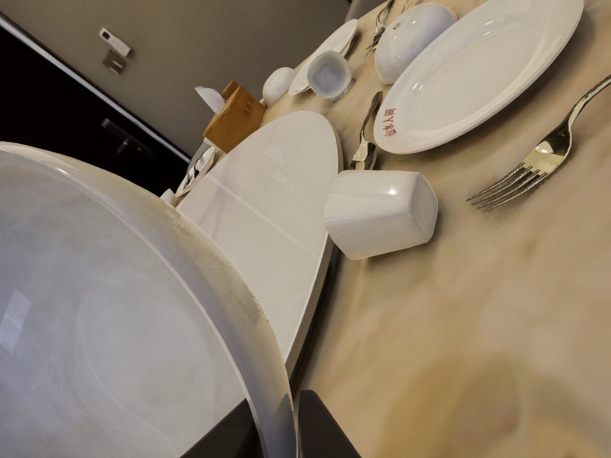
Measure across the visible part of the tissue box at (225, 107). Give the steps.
Physical size: about 15.1 cm
Endpoints: (202, 135), (240, 90)
Apparent size = sqrt((240 - 202)^2 + (135 - 90)^2) = 59 px
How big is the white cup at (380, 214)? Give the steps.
Physical size: about 8.7 cm
Endpoints: (324, 214), (437, 214)
Apparent size = 437 - 324 = 113 px
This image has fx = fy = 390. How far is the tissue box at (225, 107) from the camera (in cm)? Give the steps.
Distance from the camera = focal length * physical size / apparent size = 390 * 15.1 / 59 = 99.8 cm
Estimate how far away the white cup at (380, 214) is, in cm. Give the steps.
Distance from the camera = focal length * physical size / apparent size = 390 * 8.7 / 113 = 30.0 cm
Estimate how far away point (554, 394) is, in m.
0.18
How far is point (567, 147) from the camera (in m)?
0.25
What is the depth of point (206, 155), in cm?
128.8
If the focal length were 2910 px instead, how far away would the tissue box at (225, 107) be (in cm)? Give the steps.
Distance from the camera = focal length * physical size / apparent size = 2910 * 15.1 / 59 = 744.8 cm
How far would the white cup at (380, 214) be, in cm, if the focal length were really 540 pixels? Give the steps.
Distance from the camera = focal length * physical size / apparent size = 540 * 8.7 / 113 = 41.6 cm
